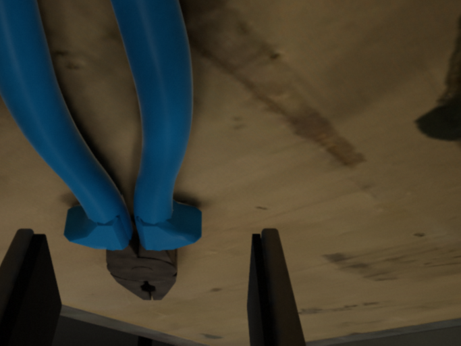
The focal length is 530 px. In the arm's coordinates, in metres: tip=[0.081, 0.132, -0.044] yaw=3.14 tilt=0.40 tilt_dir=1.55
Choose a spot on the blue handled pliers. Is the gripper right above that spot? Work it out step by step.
Blue handled pliers: pixel (163, 62)
Where the gripper would land: (156, 171)
Offset right in the image ≈ 0.005 m
Offset up in the image ≈ 0.049 m
Image right, in the arm's axes = (cos(yaw), sin(yaw)) = (cos(3.14), sin(3.14)) = (-1.000, 0.002)
Image up, in the arm's axes = (-sin(yaw), cos(yaw)) = (-0.002, -1.000)
Move = offset right × image right + offset up × image up = 0.005 × (-1.000, 0.002) + 0.049 × (-0.002, -1.000) = (-0.005, -0.049) m
Target = tip + move = (0.081, 0.132) + (-0.005, -0.049) = (0.076, 0.083) m
Length of the move = √((-0.005)² + (-0.049)²) = 0.049 m
Lined up (within 0.02 m)? 0.049 ≥ 0.02, so no
